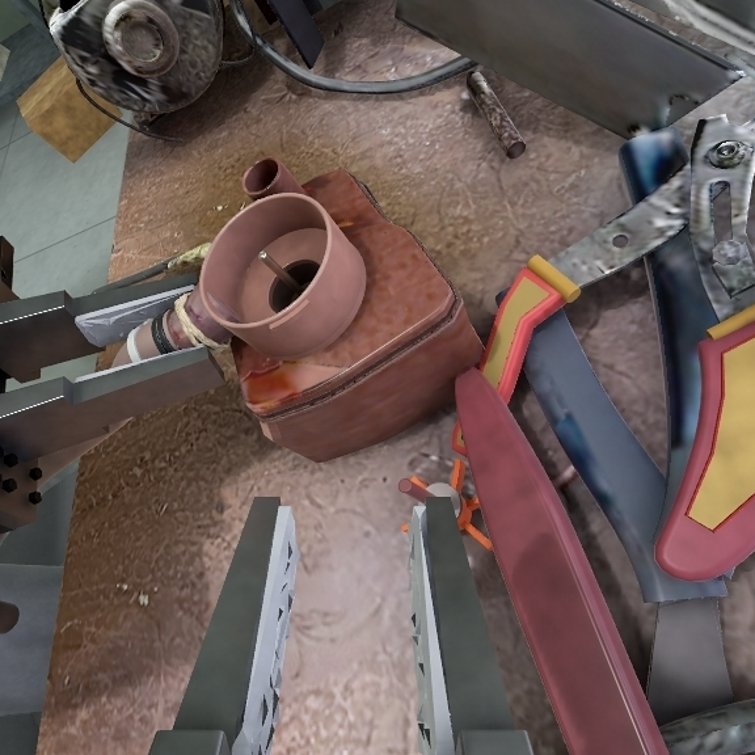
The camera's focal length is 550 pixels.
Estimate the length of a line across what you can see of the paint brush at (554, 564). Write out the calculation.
Physical size ≈ 2.1 cm
Edge pixels: (506, 585), (584, 553)
Size in the image = √((584 - 506)² + (585 - 553)²) = 84 px
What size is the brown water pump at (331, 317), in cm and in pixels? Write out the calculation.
Physical size ≈ 9.9 cm
Edge pixels: (242, 178), (404, 430)
Size in the image = √((404 - 242)² + (430 - 178)²) = 300 px
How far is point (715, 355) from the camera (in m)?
0.141
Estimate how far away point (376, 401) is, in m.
0.175
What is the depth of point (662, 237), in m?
0.163
